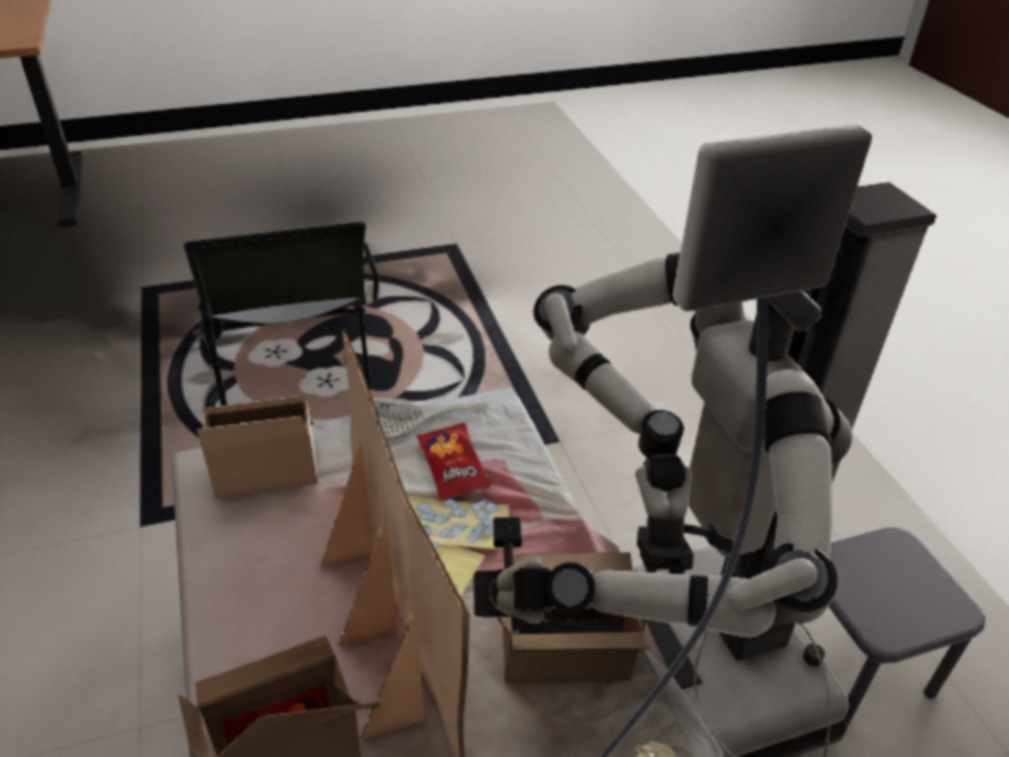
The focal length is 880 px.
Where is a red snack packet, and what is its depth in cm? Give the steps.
Pixel: (451, 456)
Endpoints: (430, 469), (475, 453)
Apparent size = sqrt((475 - 430)^2 + (469 - 453)^2) = 48 px
Actual size: about 10.2 cm
Depth = focal length * actual size / apparent size = 880 * 10.2 / 48 = 187.0 cm
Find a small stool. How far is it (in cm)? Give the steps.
Pixel: (896, 603)
Endpoints: (845, 629), (981, 610)
Apparent size = sqrt((981 - 845)^2 + (629 - 610)^2) = 137 px
Actual size: about 30.4 cm
Depth = focal length * actual size / apparent size = 880 * 30.4 / 137 = 195.3 cm
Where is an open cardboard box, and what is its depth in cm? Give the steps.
Pixel: (273, 445)
Endpoints: (203, 454), (313, 438)
Apparent size = sqrt((313 - 203)^2 + (454 - 438)^2) = 111 px
Actual size: about 21.1 cm
Depth = focal length * actual size / apparent size = 880 * 21.1 / 111 = 167.3 cm
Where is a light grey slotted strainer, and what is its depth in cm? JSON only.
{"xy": [391, 421], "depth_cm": 196.7}
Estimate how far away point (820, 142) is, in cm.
41.6
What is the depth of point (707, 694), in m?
1.79
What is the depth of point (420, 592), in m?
1.29
